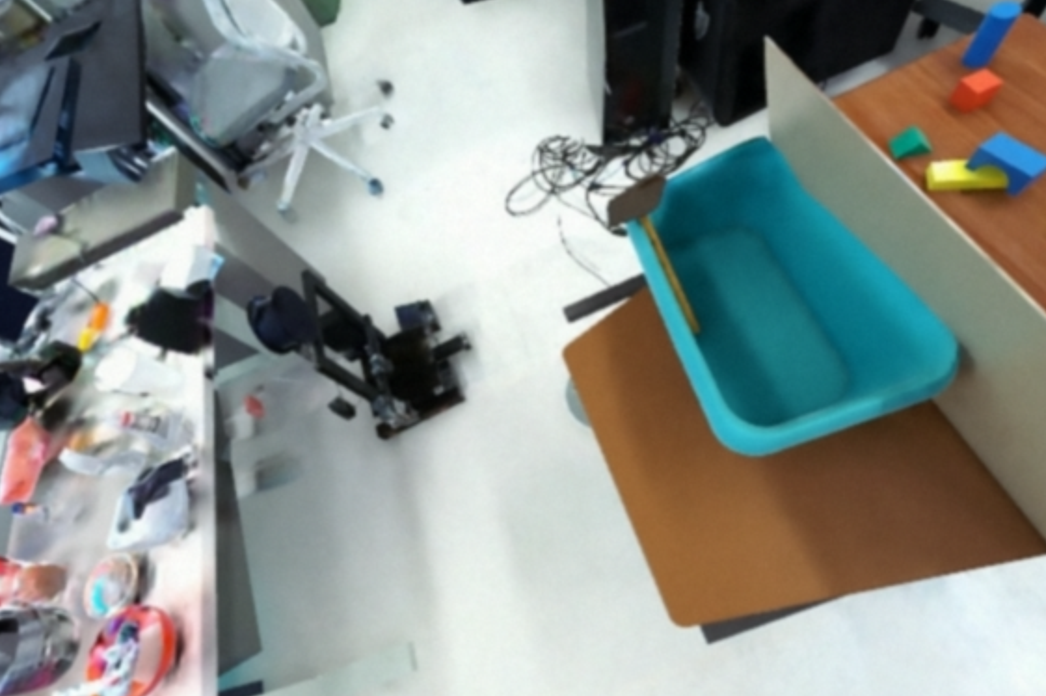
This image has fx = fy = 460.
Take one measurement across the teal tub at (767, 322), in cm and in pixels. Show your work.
Physical size ≈ 24.6 cm
Edges: (673, 344), (865, 246)
Size in the image = √((865 - 673)² + (344 - 246)²) = 216 px
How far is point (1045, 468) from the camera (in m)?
0.419
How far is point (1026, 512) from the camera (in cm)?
50.7
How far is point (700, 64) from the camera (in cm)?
151.5
